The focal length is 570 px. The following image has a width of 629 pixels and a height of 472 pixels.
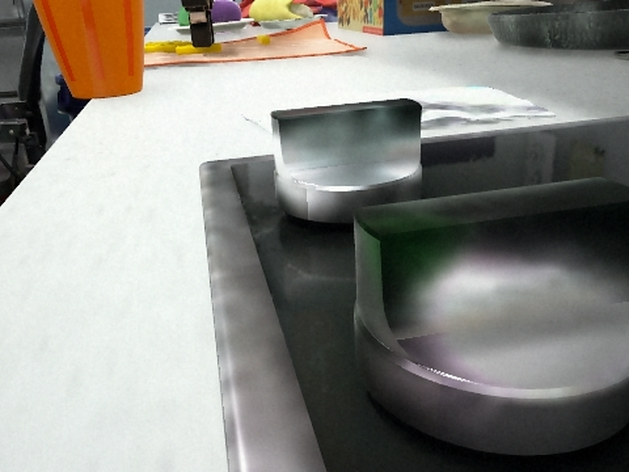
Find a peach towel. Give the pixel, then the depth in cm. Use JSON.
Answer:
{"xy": [303, 37], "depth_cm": 83.5}

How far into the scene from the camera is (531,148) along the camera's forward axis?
8.15 inches

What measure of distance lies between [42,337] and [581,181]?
10.1 cm

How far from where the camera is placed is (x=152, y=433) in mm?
86

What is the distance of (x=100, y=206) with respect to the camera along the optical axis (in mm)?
187

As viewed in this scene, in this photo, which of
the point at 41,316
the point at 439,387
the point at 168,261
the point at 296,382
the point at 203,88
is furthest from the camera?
the point at 203,88

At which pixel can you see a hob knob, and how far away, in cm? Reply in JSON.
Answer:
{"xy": [513, 340], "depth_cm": 7.2}

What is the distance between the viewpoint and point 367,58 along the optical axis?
0.562m

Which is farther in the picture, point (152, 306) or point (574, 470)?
point (152, 306)

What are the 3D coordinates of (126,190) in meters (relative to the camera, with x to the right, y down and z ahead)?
(-0.067, -0.016, 0.201)

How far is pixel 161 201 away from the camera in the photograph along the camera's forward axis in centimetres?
18.8

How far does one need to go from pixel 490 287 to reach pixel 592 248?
15 mm

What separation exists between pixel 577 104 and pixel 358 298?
0.266m

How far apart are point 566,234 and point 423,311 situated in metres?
0.021

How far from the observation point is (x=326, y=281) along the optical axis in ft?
0.392

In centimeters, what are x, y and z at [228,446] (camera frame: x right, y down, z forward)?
(-1.2, 2.9, 7.8)

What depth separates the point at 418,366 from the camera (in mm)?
70

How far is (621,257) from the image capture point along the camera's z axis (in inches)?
3.05

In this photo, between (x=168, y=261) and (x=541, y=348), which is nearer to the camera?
(x=541, y=348)
